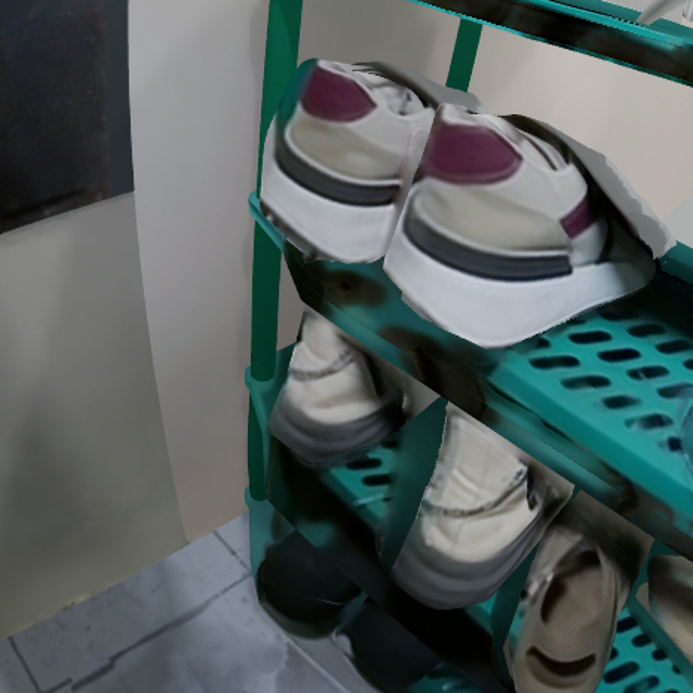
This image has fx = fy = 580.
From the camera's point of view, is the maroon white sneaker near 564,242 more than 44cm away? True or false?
false
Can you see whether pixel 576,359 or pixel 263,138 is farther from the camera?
pixel 263,138
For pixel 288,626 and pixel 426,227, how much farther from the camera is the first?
24.0cm
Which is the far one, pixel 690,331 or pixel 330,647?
pixel 330,647
